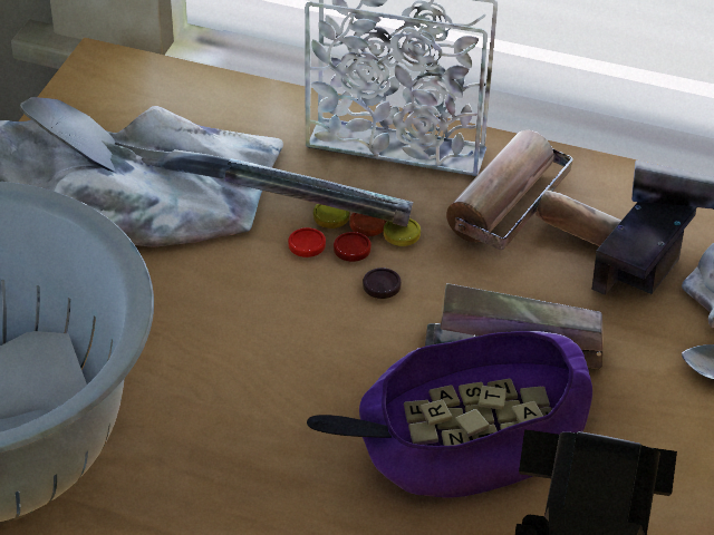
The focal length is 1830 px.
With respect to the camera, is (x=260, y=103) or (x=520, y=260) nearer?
(x=520, y=260)

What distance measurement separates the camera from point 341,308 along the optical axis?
4.793ft

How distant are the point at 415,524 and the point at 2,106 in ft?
2.630

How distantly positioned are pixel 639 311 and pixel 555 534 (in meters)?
0.503

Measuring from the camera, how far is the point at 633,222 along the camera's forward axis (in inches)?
57.97

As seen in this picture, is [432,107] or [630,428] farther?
[432,107]

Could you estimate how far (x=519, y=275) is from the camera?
149.0 cm

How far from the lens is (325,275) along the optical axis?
1488mm

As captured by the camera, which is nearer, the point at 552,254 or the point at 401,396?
the point at 401,396

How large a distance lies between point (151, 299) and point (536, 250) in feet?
1.307

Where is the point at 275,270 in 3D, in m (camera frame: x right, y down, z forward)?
(-0.067, 0.002, 1.492)

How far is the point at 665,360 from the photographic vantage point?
4.662ft

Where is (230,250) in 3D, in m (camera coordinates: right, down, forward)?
(-0.104, -0.014, 1.510)

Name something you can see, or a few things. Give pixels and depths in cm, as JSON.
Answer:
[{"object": "white large bowl", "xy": [47, 230], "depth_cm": 131.7}, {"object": "grey spatula", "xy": [231, 169], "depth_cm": 151.7}, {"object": "purple pouch", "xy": [412, 463], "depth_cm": 129.5}, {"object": "wooden roller", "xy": [534, 161], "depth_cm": 154.3}, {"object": "tile", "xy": [449, 396], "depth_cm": 135.5}, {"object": "metal rose napkin holder", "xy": [360, 144], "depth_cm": 160.7}]

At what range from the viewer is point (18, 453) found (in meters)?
1.180

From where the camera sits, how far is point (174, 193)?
1.528m

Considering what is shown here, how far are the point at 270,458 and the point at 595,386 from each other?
256 millimetres

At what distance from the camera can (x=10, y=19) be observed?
1811 millimetres
